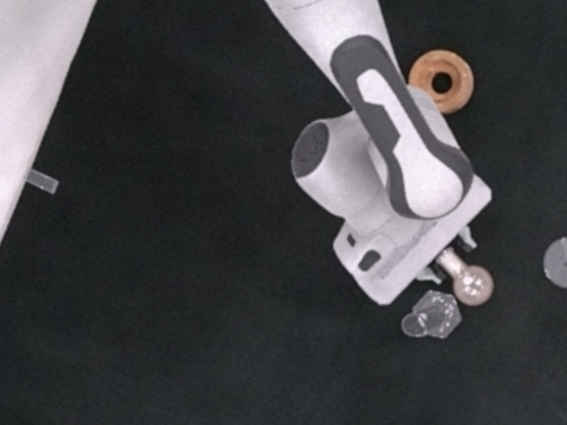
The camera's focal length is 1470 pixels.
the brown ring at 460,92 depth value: 1.88m
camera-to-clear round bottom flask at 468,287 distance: 1.85m
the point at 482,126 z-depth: 1.90m
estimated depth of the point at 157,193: 2.01m
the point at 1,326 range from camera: 2.06m
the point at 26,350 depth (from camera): 2.05m
